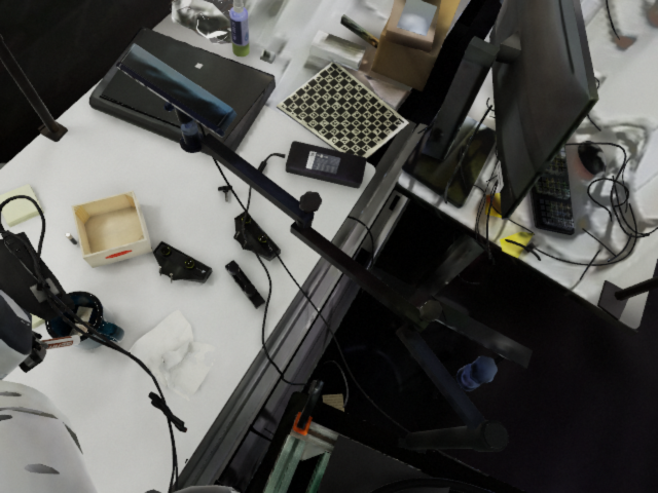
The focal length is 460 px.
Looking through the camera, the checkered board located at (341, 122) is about 4.2 feet away.
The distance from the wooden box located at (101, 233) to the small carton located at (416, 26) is 3.1 feet.
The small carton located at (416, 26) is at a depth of 4.0 feet.
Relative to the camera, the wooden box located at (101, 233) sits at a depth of 3.5 feet.
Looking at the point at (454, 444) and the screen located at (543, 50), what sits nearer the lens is the point at (454, 444).
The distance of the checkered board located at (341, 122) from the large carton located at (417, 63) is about 0.9 feet.
